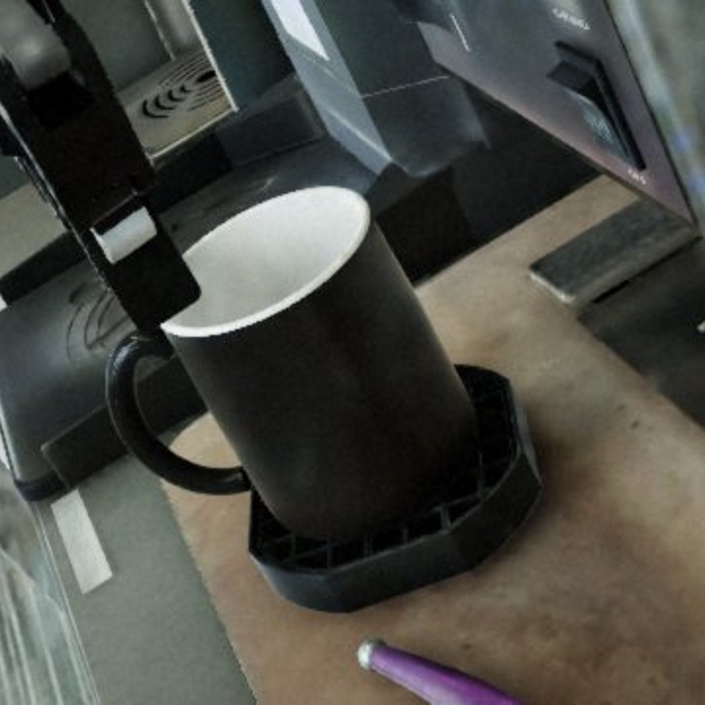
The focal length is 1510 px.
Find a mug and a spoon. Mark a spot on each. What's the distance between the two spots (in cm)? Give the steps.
Mug: pixel (361, 418), depth: about 49.9 cm
Spoon: pixel (441, 686), depth: about 46.2 cm
Difference in the image plane: about 8.3 cm
Depth difference = 49.9 - 46.2 = 3.7 cm
Distance = sqrt(difference in the image plane^2 + depth difference^2) = sqrt(8.3^2 + 3.7^2) = 9.1 cm
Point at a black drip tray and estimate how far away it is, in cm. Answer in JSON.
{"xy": [367, 580], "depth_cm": 51.6}
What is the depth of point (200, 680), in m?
0.546
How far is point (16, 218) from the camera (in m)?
1.030
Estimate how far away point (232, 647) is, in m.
0.549
